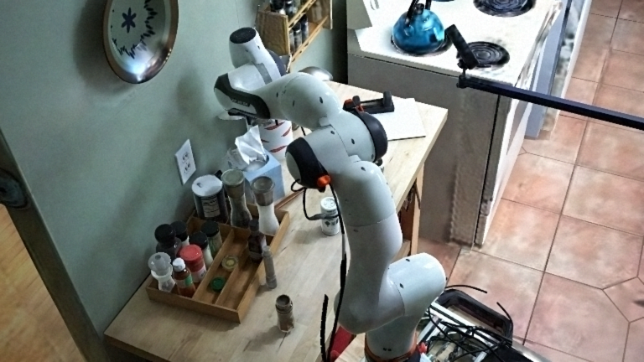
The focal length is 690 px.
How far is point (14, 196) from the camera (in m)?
1.414
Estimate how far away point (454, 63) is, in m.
2.521
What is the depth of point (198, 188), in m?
1.912
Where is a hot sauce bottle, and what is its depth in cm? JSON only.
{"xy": [184, 291], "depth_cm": 177.2}
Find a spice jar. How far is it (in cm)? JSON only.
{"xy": [283, 307], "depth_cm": 166.3}
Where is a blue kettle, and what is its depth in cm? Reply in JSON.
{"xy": [407, 31], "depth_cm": 249.3}
